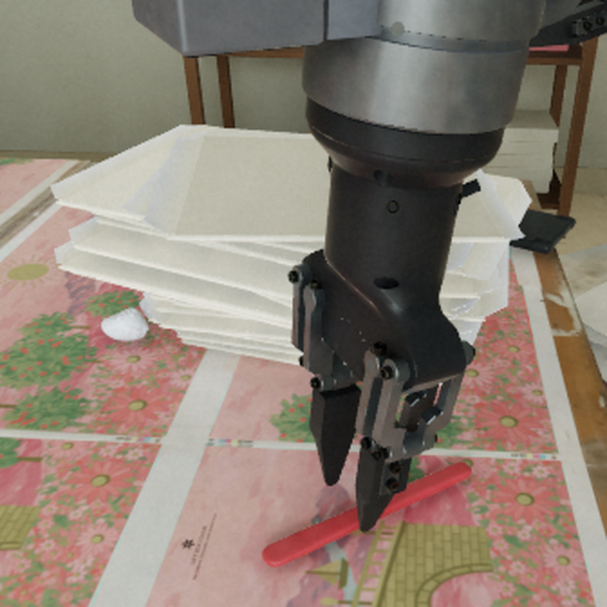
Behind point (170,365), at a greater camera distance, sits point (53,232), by 216 millimetres.
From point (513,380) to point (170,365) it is 235 millimetres.
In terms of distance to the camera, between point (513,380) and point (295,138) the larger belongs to point (295,138).
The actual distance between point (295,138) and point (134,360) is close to 200 millimetres.
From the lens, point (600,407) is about 448 millimetres away.
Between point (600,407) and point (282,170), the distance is 259 millimetres.
